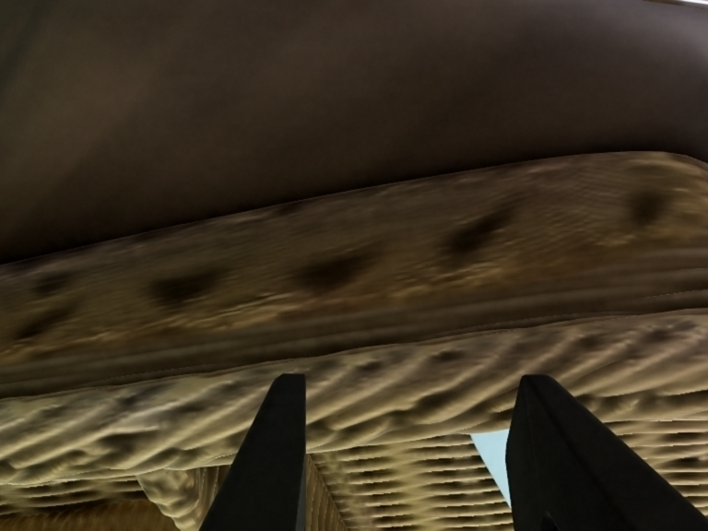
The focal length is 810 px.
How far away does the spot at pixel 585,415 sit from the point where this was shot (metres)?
0.080
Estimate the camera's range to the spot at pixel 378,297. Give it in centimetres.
14.5
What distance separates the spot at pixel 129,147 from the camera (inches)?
6.9
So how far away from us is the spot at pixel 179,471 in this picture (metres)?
0.146
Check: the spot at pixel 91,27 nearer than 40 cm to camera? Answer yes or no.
yes
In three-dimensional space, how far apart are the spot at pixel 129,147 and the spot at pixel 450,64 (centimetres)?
7.1
